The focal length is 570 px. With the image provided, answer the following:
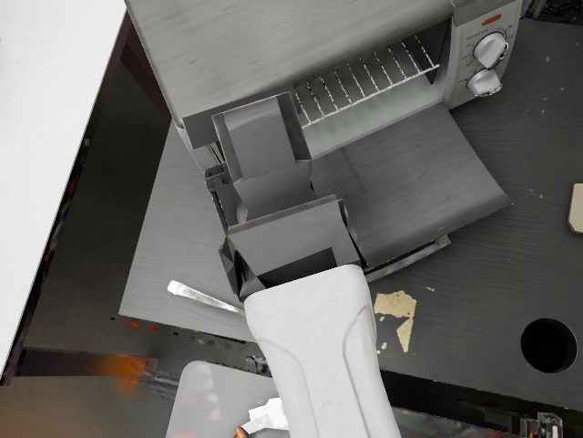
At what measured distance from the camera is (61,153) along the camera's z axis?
83.3 centimetres

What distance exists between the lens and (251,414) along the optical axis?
0.657m

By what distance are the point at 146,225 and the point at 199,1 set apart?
0.995 feet

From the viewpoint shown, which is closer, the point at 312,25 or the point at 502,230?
the point at 312,25

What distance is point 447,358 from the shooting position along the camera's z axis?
2.209ft

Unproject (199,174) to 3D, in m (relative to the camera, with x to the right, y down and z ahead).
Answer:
(-0.125, -0.060, 0.768)

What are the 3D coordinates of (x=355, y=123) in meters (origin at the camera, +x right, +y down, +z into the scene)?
(0.081, -0.120, 0.717)

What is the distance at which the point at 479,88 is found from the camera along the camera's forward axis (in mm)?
665

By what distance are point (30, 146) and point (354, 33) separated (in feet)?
1.750

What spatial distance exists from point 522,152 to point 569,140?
62 millimetres

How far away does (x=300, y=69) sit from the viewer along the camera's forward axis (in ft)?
1.847

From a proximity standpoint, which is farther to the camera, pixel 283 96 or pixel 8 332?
pixel 8 332

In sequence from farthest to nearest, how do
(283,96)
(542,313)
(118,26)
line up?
(118,26) > (542,313) > (283,96)

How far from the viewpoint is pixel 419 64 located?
728mm

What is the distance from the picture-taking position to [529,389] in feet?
2.149

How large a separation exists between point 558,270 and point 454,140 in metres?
0.201

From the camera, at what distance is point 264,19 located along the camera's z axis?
1.904 ft
